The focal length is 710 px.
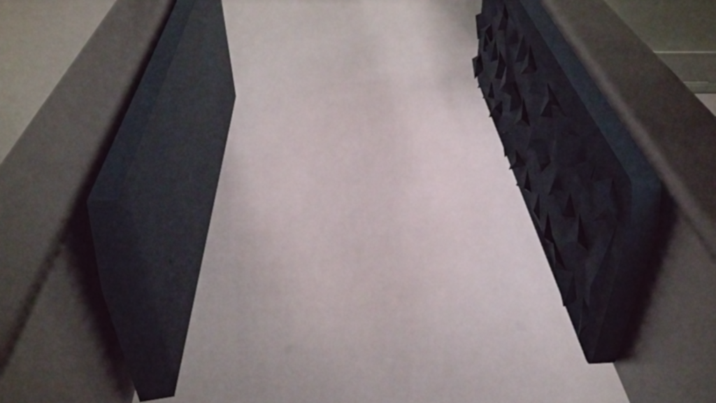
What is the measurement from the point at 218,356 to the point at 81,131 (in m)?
0.148

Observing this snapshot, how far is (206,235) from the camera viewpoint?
7.4 cm

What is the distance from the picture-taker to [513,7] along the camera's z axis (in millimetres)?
76

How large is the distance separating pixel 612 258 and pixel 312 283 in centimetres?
14.0

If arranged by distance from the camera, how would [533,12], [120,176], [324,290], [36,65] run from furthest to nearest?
[324,290]
[36,65]
[533,12]
[120,176]

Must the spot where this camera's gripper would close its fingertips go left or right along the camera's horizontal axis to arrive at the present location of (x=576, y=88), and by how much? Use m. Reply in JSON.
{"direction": "right", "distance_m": 0.019}

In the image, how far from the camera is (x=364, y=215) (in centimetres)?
18.2

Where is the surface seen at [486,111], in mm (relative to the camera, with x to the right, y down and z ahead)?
(32, -22, 174)

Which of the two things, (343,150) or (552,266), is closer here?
(552,266)

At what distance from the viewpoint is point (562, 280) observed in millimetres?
61

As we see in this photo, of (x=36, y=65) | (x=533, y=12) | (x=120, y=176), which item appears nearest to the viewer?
(x=120, y=176)

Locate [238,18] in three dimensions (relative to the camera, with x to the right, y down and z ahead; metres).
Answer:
(-0.028, -0.043, 0.165)

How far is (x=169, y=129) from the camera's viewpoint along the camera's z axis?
0.061 meters

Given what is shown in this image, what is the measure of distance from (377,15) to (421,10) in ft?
0.034

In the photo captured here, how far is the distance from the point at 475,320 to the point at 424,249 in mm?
26

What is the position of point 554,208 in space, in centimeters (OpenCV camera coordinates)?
(1.8, 0.1, 6.5)

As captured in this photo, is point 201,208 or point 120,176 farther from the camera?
point 201,208

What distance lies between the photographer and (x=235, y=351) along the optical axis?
193 mm

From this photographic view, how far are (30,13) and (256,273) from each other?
82 millimetres

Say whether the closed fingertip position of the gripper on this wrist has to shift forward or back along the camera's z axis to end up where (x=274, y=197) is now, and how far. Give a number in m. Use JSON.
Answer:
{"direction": "forward", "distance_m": 0.085}

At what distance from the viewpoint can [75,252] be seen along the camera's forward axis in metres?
0.046

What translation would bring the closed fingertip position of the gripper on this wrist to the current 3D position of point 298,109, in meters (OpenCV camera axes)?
(-0.013, 0.001, 0.078)

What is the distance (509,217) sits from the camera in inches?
7.21

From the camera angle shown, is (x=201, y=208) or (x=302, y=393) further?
(x=302, y=393)

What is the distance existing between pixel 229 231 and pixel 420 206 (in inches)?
1.95

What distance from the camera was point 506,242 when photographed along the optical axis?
0.185 meters

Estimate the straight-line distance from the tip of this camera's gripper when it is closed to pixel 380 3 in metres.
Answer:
0.074
